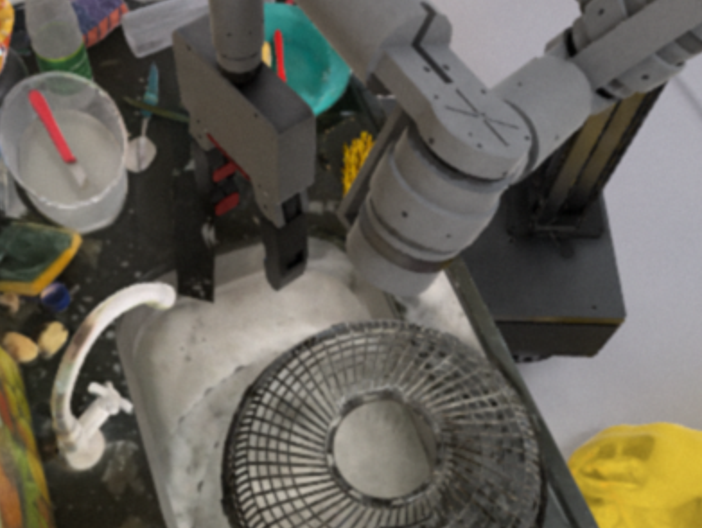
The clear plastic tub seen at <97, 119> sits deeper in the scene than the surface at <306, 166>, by 29.9 centimeters.
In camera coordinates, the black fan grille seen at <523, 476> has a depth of 89.6 centimeters.
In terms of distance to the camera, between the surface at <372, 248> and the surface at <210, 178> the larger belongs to the surface at <210, 178>.
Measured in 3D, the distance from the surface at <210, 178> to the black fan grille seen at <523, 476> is 47.1 centimeters.
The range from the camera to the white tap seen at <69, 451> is 91.5 centimeters.
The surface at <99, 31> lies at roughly 118.5 centimeters from the camera.
